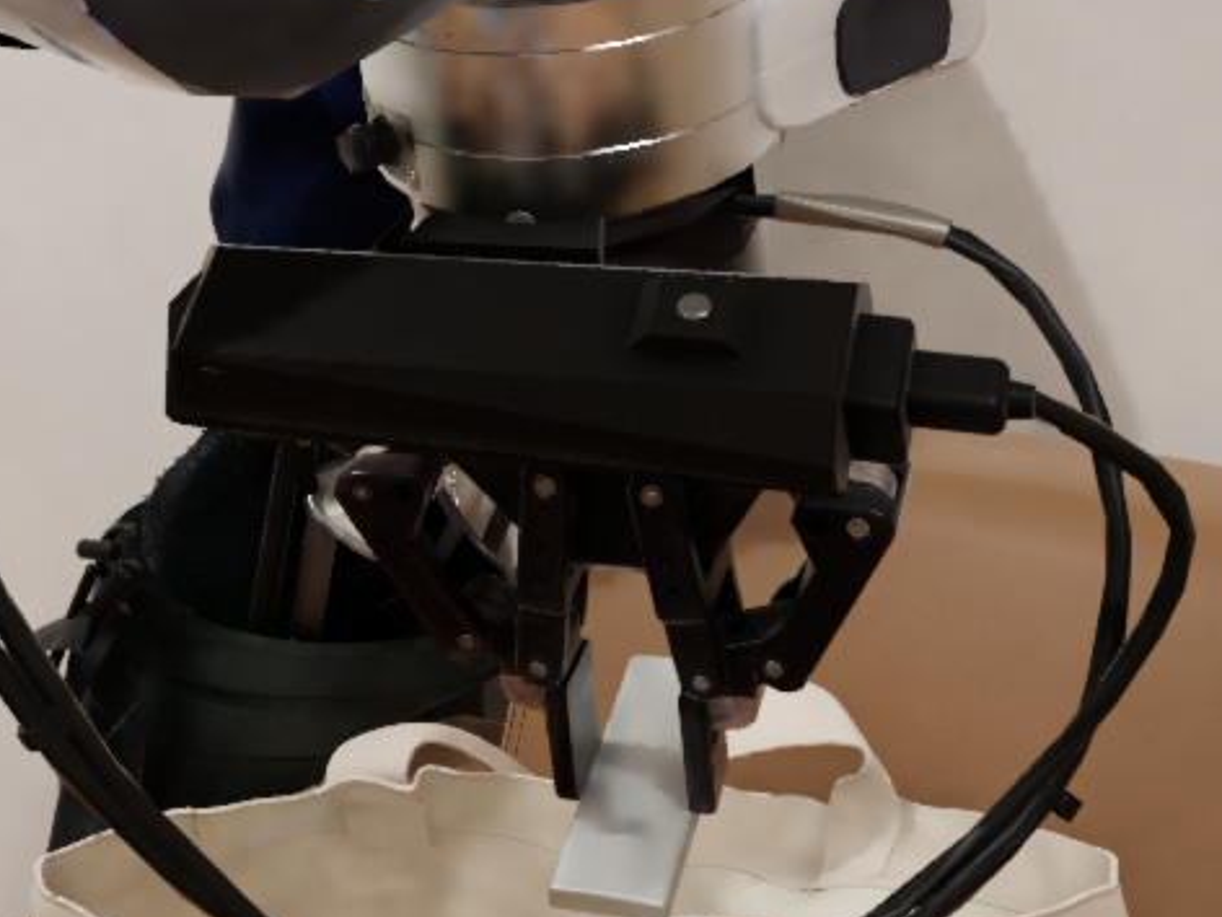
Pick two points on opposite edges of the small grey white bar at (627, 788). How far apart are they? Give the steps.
Real size ~ 2.9 cm
Edge pixels: (587, 775), (688, 808)
Size in pixels = sqrt((688 - 587)**2 + (808 - 775)**2) = 106 px
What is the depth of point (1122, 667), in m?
0.456
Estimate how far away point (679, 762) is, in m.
0.600
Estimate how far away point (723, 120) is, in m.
0.463
